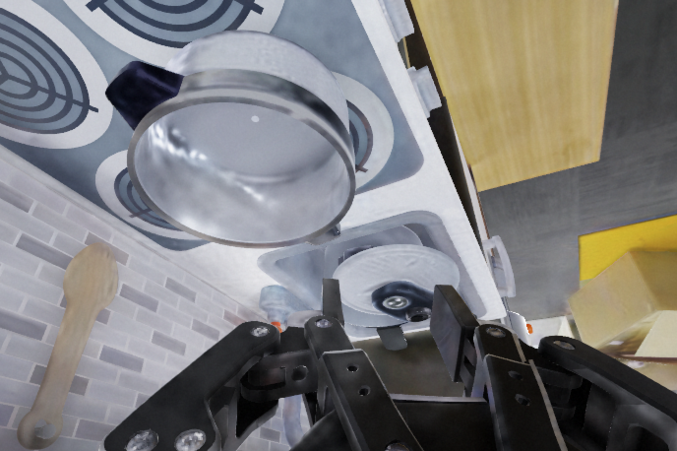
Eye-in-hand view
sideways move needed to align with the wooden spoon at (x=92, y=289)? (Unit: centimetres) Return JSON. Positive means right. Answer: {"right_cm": -20.9}
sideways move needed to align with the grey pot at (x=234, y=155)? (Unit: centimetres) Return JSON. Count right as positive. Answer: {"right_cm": -8.8}
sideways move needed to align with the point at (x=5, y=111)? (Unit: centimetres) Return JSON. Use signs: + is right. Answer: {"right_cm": -23.1}
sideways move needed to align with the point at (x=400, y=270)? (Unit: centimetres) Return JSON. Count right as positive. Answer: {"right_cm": 4.9}
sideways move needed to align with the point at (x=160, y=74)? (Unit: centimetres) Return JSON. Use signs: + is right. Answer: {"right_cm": -9.8}
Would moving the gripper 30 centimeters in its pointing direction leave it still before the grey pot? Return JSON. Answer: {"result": false}
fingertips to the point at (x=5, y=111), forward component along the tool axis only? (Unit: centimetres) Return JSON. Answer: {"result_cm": 10.8}
